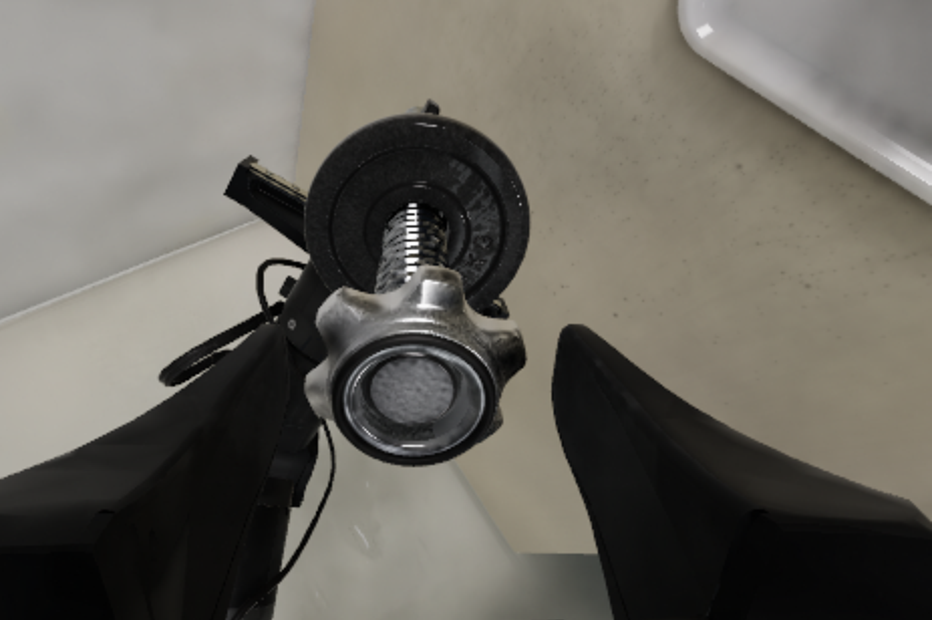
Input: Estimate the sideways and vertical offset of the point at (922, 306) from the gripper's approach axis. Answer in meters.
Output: It's 0.258m right and 0.058m down.
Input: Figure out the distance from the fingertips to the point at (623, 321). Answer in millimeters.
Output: Around 353mm, I'd say.
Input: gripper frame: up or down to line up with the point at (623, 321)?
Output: It's down in the gripper's frame.
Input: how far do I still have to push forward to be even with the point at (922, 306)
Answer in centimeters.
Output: 12.7cm.
